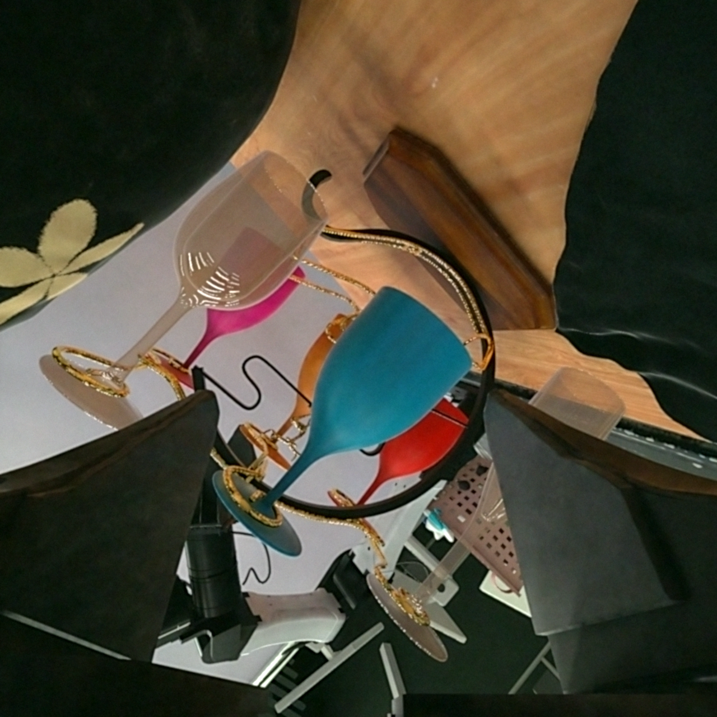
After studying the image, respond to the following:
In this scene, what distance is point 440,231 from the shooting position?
1.288 feet

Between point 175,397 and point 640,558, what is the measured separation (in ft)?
2.97

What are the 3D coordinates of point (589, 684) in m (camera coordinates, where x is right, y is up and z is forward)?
(0.047, -0.066, 0.092)

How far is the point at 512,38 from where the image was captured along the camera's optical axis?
228mm

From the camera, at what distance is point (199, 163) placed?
0.916 feet

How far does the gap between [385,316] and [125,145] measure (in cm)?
16.3

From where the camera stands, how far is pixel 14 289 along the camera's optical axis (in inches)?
9.68

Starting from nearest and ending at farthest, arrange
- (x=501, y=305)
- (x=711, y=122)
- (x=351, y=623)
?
(x=711, y=122) → (x=501, y=305) → (x=351, y=623)

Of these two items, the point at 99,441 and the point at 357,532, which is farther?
the point at 357,532

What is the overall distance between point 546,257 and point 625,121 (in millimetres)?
157

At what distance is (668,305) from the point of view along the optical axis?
0.786 ft

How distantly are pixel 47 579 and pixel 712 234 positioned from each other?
0.841ft

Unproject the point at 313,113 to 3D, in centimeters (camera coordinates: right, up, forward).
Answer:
(-4.3, 23.8, 43.6)

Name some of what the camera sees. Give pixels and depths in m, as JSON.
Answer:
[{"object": "wine glass rack", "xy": [403, 167], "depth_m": 0.358}, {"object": "blue wine glass", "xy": [392, 335], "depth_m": 0.270}, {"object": "clear wine glass", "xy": [263, 240], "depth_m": 0.256}]

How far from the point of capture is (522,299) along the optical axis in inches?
14.88

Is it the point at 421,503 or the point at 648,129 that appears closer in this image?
the point at 648,129

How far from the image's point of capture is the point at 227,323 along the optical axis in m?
0.46

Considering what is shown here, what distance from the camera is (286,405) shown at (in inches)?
37.55
